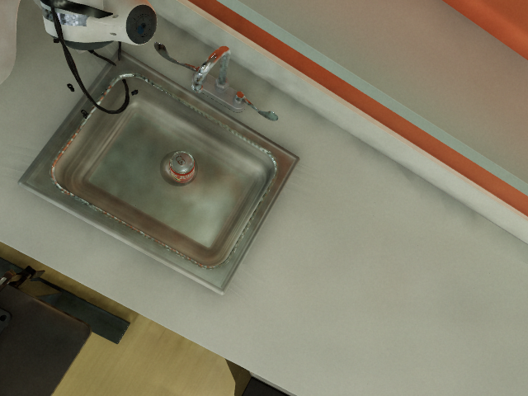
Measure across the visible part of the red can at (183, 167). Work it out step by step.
Physical span ~ 5.4 cm
Endpoints: (169, 167), (194, 167)
Span in pixels = 194 - 169 = 25 px
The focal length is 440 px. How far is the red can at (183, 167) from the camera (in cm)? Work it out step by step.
Depth = focal length * physical span / span in pixels = 440 * 5.4 / 25 = 95.0 cm
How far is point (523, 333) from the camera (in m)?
1.14
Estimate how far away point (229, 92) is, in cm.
102.9
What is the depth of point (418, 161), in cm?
107.1
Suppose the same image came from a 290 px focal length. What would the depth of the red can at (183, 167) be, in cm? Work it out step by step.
Depth = focal length * physical span / span in pixels = 290 * 5.4 / 25 = 62.6 cm
